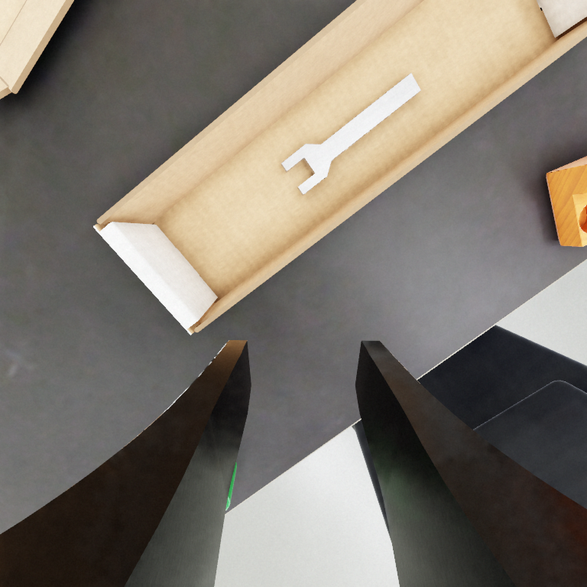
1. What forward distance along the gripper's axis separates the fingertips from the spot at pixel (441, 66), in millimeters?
About 133 mm.
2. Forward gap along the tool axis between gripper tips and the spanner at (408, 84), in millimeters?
About 124 mm.
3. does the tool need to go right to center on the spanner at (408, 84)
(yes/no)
Yes.
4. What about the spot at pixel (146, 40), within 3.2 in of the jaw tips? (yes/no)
No.
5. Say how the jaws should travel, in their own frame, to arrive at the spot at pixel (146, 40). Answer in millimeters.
Left: 85 mm, up: 116 mm, forward: 132 mm.
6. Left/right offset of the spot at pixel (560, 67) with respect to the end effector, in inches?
Right: 6.2 in.
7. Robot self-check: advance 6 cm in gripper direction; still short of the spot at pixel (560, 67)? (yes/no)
Yes.
